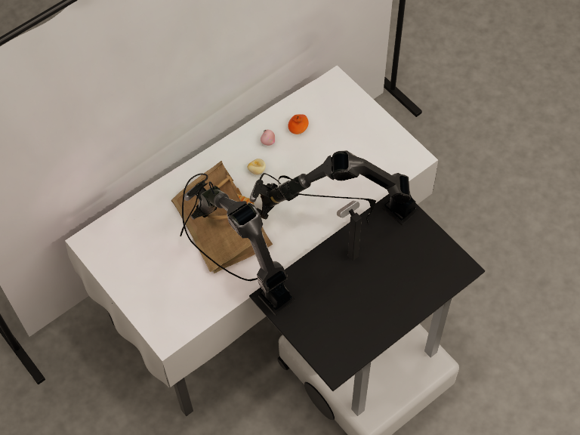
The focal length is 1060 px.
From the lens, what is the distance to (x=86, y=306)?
4830 millimetres

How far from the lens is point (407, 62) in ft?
18.05

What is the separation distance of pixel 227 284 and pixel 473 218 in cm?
149.8

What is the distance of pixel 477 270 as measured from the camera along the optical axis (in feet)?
13.04

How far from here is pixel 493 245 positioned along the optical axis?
16.256 ft

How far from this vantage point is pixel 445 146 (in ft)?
17.18

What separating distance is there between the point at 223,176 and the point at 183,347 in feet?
2.28

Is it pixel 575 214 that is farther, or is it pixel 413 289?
pixel 575 214

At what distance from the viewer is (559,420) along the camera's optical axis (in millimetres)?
4529

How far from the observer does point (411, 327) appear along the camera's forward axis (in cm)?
386.2

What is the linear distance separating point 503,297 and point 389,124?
1019 millimetres

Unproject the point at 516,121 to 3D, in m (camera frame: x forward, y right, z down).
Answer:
(5.305, 1.130, -0.480)

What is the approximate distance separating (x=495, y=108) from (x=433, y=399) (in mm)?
1633

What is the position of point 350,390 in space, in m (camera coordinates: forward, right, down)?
(4.346, 0.246, 0.706)

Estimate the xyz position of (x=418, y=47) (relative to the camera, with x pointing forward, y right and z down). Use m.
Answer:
(5.547, 0.672, -0.884)

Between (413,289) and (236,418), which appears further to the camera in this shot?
(236,418)

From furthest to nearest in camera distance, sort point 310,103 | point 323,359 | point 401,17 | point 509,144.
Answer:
1. point 509,144
2. point 401,17
3. point 310,103
4. point 323,359

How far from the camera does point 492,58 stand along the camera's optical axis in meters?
5.50

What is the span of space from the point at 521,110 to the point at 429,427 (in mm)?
1741

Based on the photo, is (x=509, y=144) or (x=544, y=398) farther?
(x=509, y=144)

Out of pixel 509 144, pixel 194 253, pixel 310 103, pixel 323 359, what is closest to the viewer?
pixel 323 359

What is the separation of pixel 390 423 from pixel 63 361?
1482 mm

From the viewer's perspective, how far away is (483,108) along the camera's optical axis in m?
5.35
